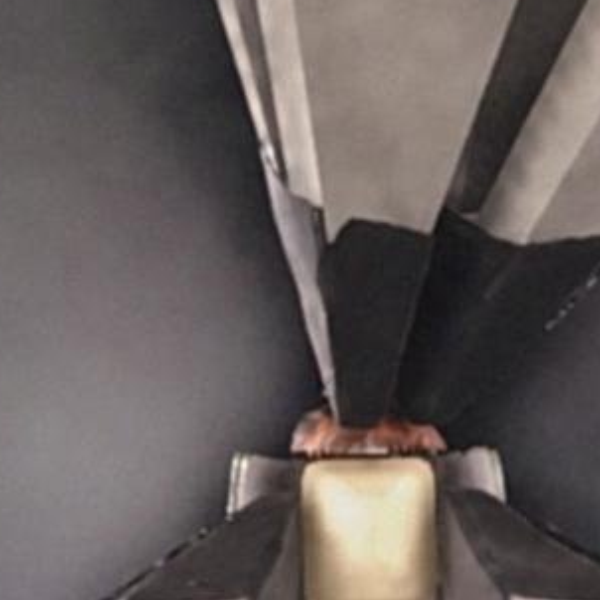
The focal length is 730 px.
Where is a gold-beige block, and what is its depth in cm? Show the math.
Location: (376, 531)
Endpoints: (304, 536), (434, 533)
Apparent span = sqrt((434 - 304)^2 + (536 - 533)^2) = 130 px
Physical span ≈ 1.5 cm
Distance = focal length * physical span / apparent span = 730 * 1.5 / 130 = 8.4 cm
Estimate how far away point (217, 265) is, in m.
0.100
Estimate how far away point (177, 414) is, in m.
0.098
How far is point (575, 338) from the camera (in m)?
0.099
